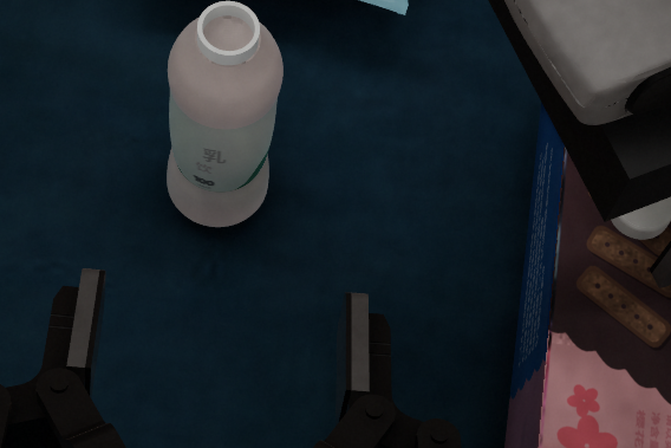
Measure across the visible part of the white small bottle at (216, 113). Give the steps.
True span ≈ 3.5 cm
Endpoints: (168, 113), (276, 114)
Span in the image = √((276 - 168)² + (114 - 113)²) = 108 px
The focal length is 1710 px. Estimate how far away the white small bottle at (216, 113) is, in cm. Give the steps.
Distance = focal length × true span / span in the image = 1710 × 3.5 / 108 = 55.4 cm
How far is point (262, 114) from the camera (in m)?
0.541
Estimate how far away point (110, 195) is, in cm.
61.7
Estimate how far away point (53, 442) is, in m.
0.468
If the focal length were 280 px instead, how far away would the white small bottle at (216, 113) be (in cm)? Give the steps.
Distance = focal length × true span / span in the image = 280 × 3.5 / 108 = 9.1 cm
